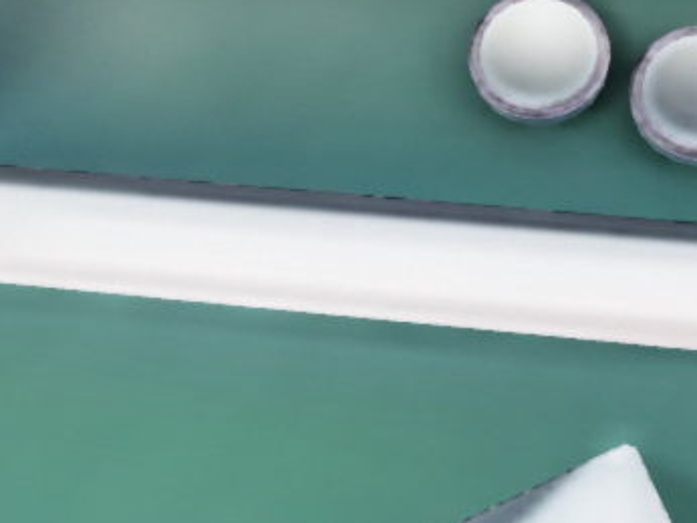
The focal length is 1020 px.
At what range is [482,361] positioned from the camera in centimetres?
37.4

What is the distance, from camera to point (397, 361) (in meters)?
0.38

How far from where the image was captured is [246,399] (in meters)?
0.39

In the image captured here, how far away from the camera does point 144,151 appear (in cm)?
42.8

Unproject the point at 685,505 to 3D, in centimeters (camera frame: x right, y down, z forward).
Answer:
(11.5, 8.4, 34.5)

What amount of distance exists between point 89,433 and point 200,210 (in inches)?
3.58

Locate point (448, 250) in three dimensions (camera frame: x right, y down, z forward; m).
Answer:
(0.038, -0.004, 0.386)

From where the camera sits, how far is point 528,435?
363 millimetres

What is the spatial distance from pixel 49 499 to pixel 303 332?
107mm

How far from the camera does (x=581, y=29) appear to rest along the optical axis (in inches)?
14.71

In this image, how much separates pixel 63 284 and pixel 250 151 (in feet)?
0.28

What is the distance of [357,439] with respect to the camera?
0.38m

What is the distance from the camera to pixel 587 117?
38.7cm

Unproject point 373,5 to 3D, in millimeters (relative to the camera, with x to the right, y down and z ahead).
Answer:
(10, -107, 420)

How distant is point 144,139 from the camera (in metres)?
0.43
